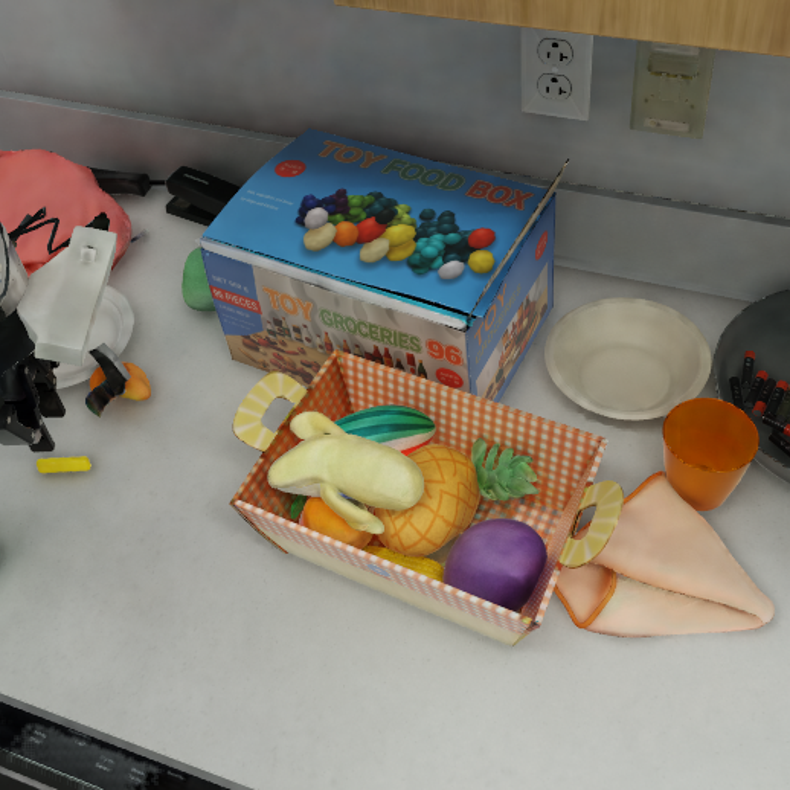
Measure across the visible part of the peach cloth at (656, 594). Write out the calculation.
Real size ≈ 12.7 cm
Edge pixels: (611, 635), (719, 539)
Size in pixels = √((719 − 611)² + (635 − 539)²) = 144 px
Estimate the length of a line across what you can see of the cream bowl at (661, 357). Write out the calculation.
Real size ≈ 15.9 cm
Edge pixels: (544, 358), (710, 358)
Size in pixels = 710 − 544 = 166 px
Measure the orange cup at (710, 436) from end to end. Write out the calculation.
Real size ≈ 9.1 cm
Edge pixels: (674, 490), (732, 404)
Size in pixels = √((732 − 674)² + (490 − 404)²) = 104 px
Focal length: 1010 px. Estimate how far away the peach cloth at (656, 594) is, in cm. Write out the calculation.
Depth = focal length × real size / size in pixels = 1010 × 12.7 / 144 = 89.1 cm
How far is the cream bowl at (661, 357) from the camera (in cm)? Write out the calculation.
Depth = focal length × real size / size in pixels = 1010 × 15.9 / 166 = 96.7 cm
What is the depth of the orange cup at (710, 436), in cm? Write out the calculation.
Depth = focal length × real size / size in pixels = 1010 × 9.1 / 104 = 88.4 cm
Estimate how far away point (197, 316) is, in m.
1.128
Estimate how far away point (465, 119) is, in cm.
106.9
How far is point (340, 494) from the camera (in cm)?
80.9
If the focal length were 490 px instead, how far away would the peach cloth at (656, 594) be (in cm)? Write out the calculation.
Depth = focal length × real size / size in pixels = 490 × 12.7 / 144 = 43.2 cm
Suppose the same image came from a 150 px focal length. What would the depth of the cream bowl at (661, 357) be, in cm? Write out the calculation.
Depth = focal length × real size / size in pixels = 150 × 15.9 / 166 = 14.4 cm
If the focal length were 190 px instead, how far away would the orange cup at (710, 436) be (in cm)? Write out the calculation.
Depth = focal length × real size / size in pixels = 190 × 9.1 / 104 = 16.6 cm
